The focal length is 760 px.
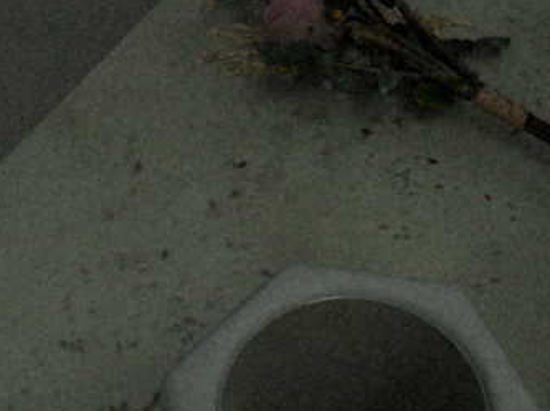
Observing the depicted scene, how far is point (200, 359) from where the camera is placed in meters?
0.090

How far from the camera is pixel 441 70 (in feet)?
1.189

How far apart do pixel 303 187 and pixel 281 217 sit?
2.1 centimetres

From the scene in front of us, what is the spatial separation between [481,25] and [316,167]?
0.501ft

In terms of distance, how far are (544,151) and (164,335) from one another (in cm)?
20.1

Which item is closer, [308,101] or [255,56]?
[308,101]

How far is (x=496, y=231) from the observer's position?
0.333 metres

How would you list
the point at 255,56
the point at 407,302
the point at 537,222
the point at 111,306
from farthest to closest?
the point at 255,56, the point at 537,222, the point at 111,306, the point at 407,302

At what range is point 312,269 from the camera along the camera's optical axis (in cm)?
9.9

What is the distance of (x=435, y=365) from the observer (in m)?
0.099

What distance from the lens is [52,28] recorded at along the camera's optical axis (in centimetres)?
44.5

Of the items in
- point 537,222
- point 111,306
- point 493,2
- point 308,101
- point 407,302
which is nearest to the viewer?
point 407,302

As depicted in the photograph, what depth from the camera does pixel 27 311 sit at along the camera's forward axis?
31.2cm

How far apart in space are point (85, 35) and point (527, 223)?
26.6cm

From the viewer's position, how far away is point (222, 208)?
1.136 ft

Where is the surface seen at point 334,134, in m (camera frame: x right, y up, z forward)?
(0.030, 0.035, 0.378)

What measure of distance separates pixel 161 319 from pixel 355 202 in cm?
10.2

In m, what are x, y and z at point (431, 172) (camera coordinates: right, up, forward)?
(0.074, 0.016, 0.358)

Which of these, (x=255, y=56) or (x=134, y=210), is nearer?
(x=134, y=210)

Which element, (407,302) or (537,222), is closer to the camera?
(407,302)

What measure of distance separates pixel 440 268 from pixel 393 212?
36 millimetres

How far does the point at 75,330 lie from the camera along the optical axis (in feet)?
1.001

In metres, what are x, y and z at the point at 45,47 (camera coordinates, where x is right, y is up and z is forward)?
(-0.129, 0.089, 0.433)
